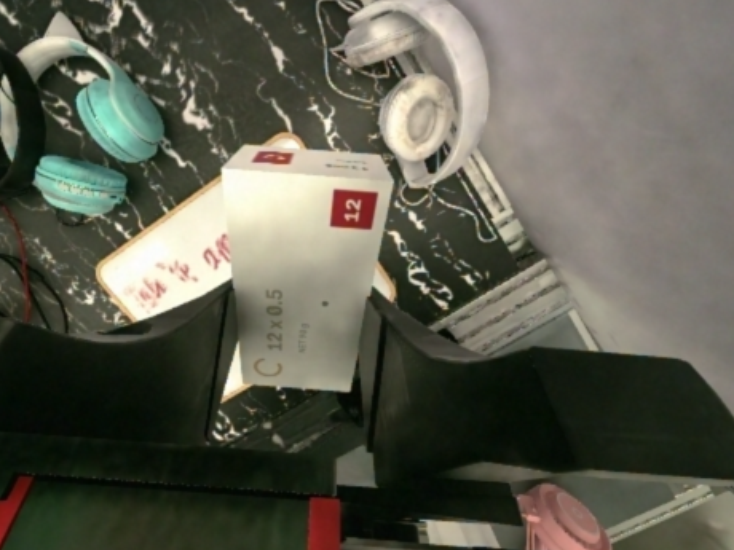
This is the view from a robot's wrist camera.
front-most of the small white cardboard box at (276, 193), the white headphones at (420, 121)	the small white cardboard box
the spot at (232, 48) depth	31.8 cm
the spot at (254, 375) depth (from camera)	15.1 cm
